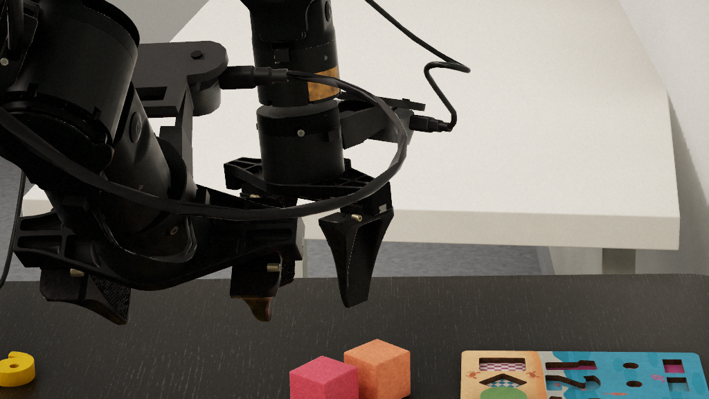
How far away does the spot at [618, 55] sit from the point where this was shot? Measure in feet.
From where the picture was taken, the spot at [618, 55] is about 7.1 ft away.
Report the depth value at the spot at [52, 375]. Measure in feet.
The estimated depth of the spot at [52, 375] from the camera is 4.6 ft.
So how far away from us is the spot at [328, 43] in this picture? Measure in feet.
The camera depth at the spot at [328, 43] is 4.0 ft.
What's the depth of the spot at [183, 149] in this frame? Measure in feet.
The spot at [183, 149] is at a depth of 2.9 ft.
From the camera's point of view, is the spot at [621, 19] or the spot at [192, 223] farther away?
Of the two, the spot at [192, 223] and the spot at [621, 19], the farther is the spot at [621, 19].
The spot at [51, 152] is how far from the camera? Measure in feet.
The spot at [51, 152] sits 2.4 ft from the camera.
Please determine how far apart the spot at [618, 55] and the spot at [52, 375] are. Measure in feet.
Taking depth into account, the spot at [618, 55] and the spot at [52, 375] are 3.2 ft apart.
